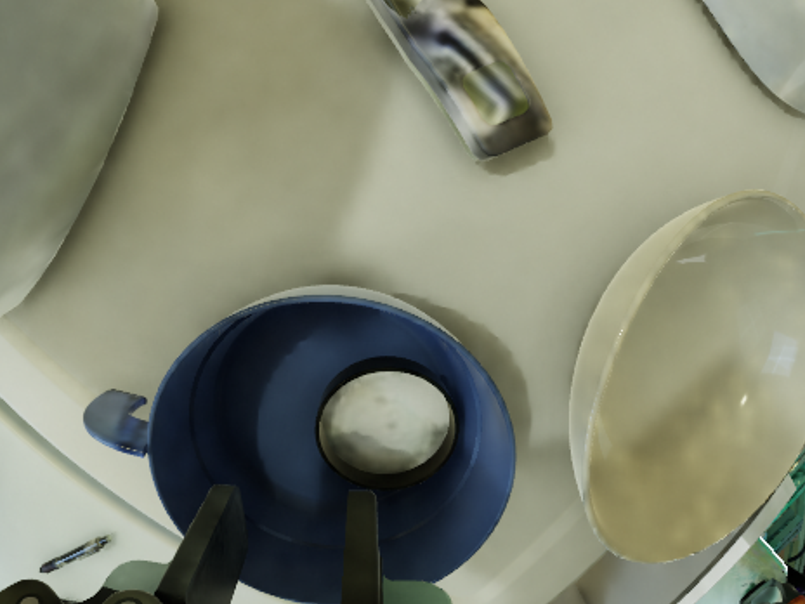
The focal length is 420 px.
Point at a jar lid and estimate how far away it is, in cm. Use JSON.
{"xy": [363, 438], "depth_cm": 15.5}
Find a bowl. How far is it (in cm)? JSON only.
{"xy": [660, 429], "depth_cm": 15.7}
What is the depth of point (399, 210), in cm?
14.3
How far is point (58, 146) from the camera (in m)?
0.10
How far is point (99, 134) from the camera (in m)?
0.12
